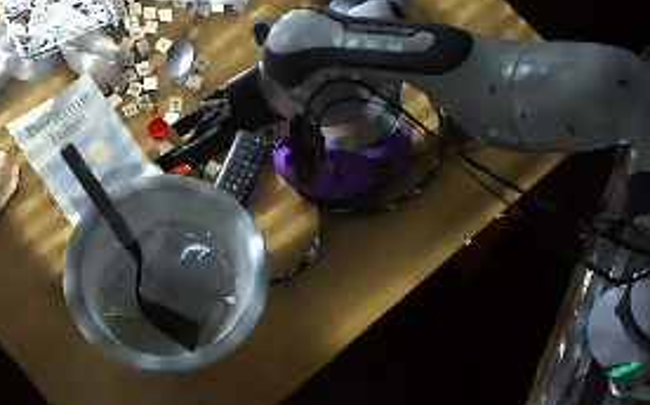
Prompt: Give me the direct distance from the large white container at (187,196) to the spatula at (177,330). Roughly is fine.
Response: roughly 0.2 m

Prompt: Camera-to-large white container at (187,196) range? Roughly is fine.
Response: roughly 1.9 m

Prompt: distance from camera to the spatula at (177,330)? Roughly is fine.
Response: roughly 1.9 m

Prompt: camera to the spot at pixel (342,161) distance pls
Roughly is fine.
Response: roughly 2.1 m

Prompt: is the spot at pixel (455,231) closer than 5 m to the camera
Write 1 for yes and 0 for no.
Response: 1

